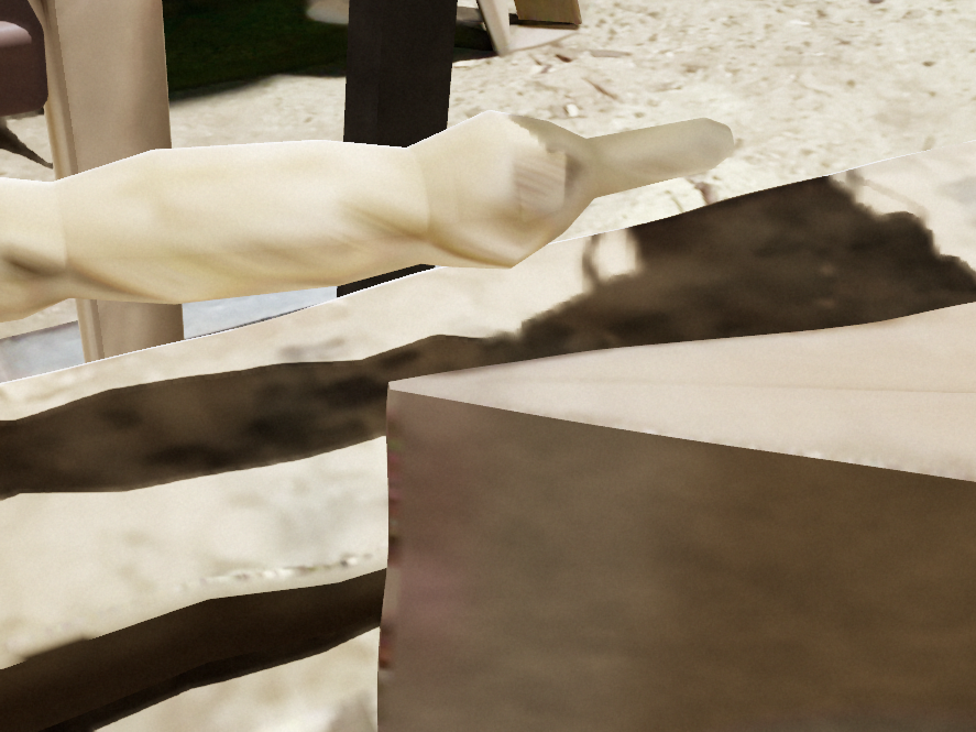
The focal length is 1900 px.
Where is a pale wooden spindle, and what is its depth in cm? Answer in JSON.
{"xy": [454, 211], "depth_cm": 46.5}
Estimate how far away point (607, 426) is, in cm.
36.6
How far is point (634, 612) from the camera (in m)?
0.397
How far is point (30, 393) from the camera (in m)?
0.489
